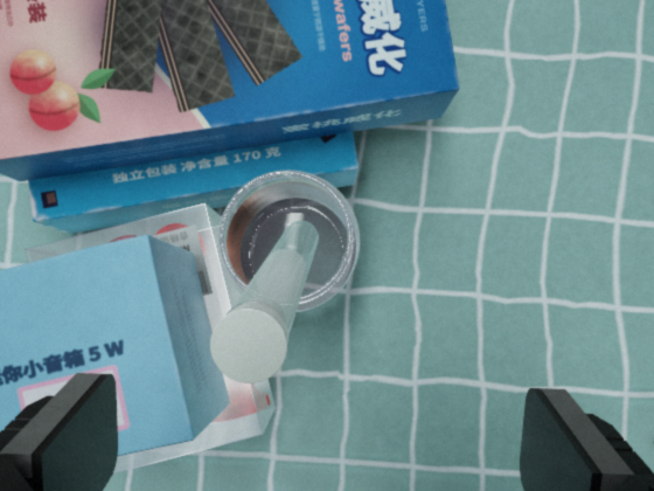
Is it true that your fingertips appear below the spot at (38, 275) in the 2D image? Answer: Yes
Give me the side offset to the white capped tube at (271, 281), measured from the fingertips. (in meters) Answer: Left: 0.017 m
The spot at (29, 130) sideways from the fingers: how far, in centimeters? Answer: Left: 12.7 cm
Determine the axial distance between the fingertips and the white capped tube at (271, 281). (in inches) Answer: 3.0 in
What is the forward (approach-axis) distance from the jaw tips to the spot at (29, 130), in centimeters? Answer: 16.1 cm
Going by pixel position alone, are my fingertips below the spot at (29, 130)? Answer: Yes
